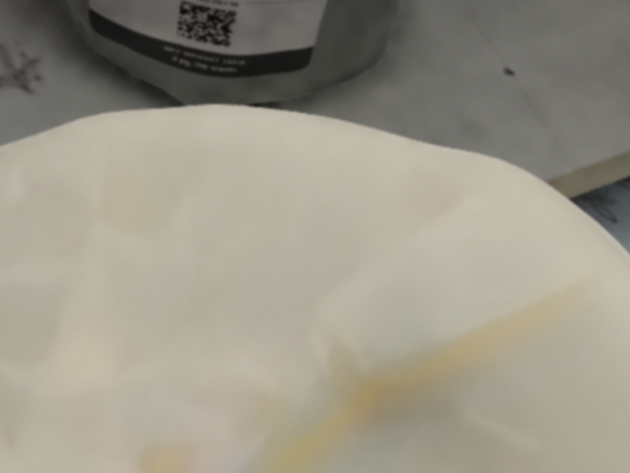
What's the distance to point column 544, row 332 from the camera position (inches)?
Roughly 5.6 inches from the viewpoint.
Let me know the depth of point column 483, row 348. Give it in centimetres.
That's 14.3 centimetres.
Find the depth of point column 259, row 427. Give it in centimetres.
The camera is 14.8 centimetres from point column 259, row 427.
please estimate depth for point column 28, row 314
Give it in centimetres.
Maybe 15.7 centimetres.
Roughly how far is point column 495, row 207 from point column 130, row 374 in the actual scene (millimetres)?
roughly 35 millimetres
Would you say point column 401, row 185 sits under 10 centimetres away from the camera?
no
